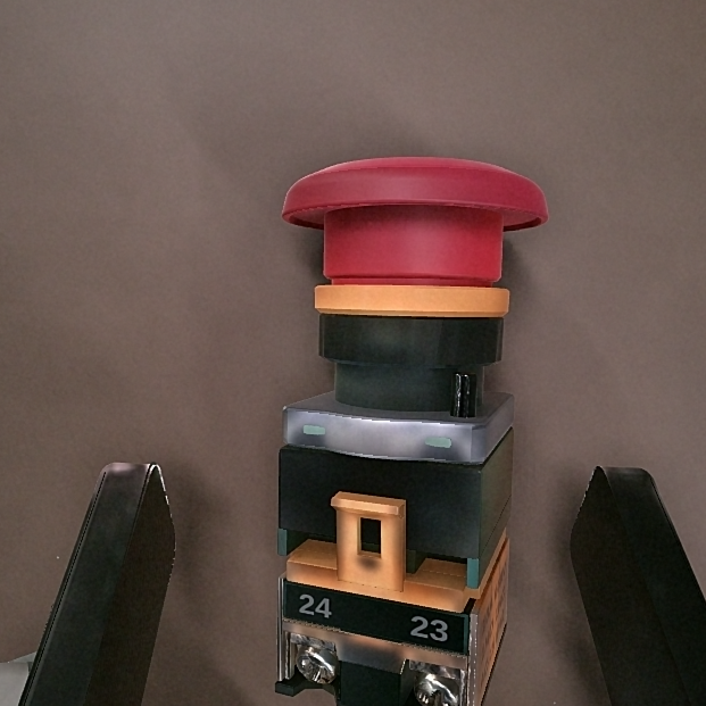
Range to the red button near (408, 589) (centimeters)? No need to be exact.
I'd say 9 cm.
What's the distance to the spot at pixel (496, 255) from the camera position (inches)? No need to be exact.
That's 4 in.
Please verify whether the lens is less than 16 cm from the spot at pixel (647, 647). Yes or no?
yes
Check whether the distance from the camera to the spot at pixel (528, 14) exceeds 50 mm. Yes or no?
yes
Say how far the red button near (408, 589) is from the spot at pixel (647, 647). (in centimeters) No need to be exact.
Approximately 3 cm.
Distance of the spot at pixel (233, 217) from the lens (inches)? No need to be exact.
5 in or so.
